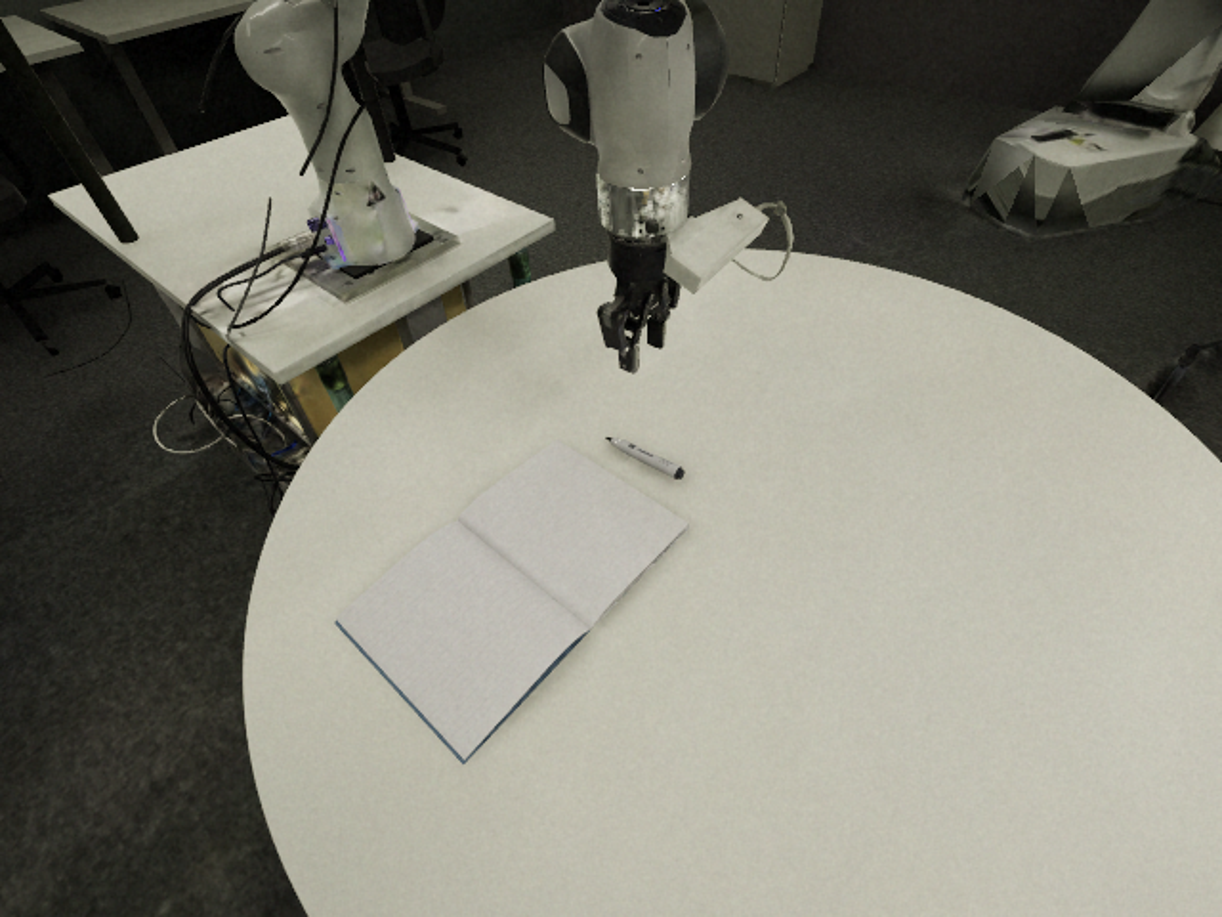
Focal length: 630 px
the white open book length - 351 mm
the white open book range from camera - 662 mm
